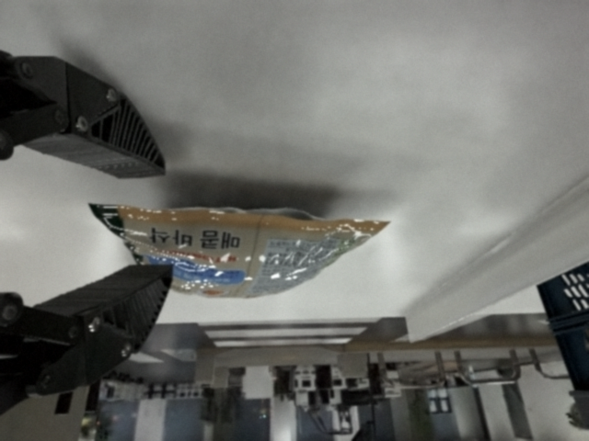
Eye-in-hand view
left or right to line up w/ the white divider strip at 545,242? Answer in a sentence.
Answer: The lateral correction needed for the white divider strip at 545,242 is to the right.
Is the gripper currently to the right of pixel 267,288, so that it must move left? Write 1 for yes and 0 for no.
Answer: 0
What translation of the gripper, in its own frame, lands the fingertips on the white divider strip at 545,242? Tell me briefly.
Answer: Shift 27.5 centimeters right, 1.9 centimeters down and 10.5 centimeters forward.
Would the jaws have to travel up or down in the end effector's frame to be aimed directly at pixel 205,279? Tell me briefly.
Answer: Move the gripper down.
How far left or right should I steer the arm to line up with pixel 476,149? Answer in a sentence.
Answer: The left/right gap between the gripper fingers and pixel 476,149 measures 18.3 centimeters right.
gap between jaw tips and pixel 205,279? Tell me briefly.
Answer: Right now, pixel 205,279 is 6.0 centimeters from the gripper tips.
